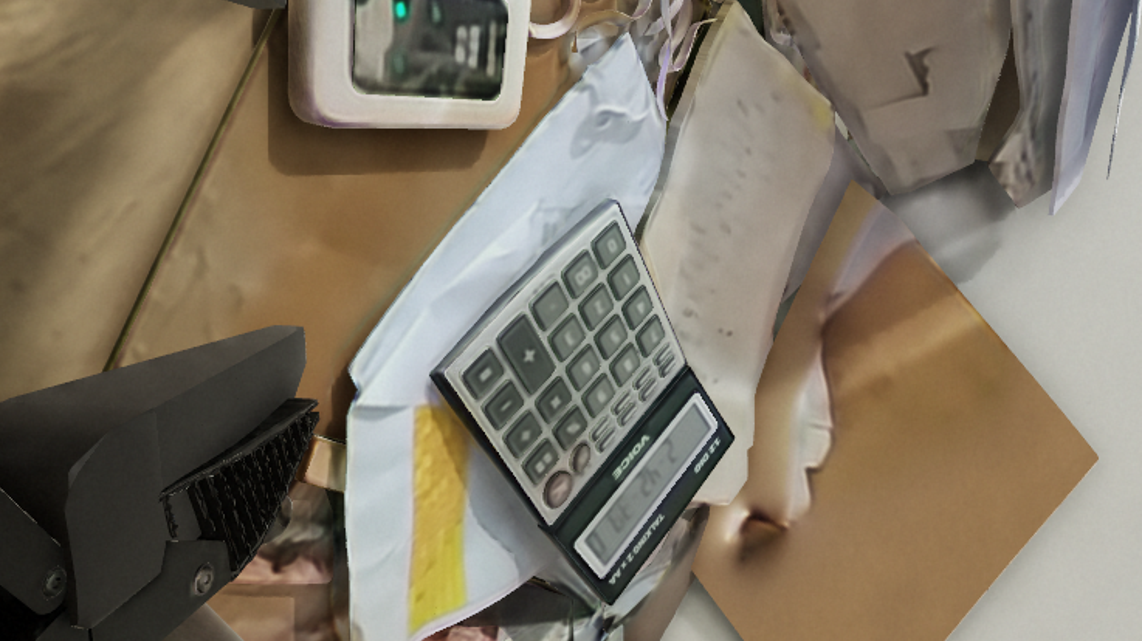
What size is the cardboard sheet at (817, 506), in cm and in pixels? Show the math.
Physical span: about 26.3 cm
Endpoints: (725, 616), (980, 314)
Span in the image = sqrt((980 - 725)^2 + (616 - 314)^2) = 395 px
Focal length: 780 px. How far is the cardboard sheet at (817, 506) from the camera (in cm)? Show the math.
Distance from the camera = focal length * physical span / span in the image = 780 * 26.3 / 395 = 51.9 cm
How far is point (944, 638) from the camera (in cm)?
45.0
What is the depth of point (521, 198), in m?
0.351
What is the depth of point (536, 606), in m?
0.454
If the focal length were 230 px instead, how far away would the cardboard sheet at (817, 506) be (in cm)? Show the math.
Distance from the camera = focal length * physical span / span in the image = 230 * 26.3 / 395 = 15.3 cm
